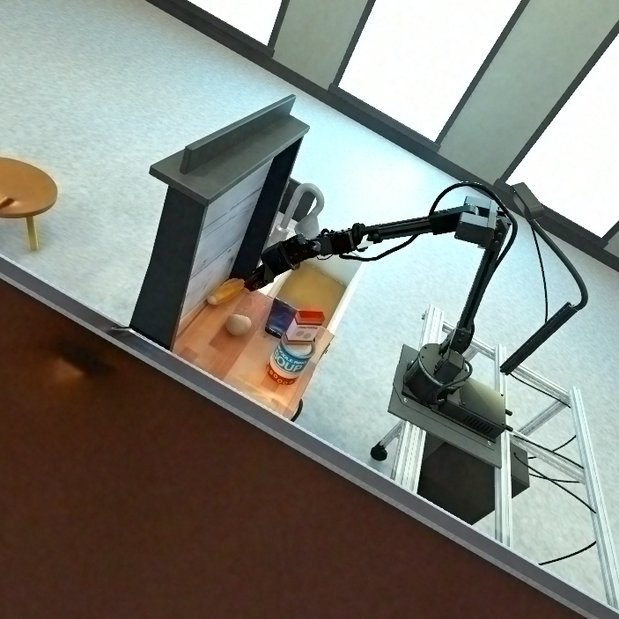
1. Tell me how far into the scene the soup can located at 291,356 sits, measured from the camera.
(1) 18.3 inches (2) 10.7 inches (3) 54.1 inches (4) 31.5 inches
4
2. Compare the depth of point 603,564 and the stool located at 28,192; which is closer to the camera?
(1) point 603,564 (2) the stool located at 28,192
1
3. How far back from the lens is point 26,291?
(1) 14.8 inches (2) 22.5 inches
2
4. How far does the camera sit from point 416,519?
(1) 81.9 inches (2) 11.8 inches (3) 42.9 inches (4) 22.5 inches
4
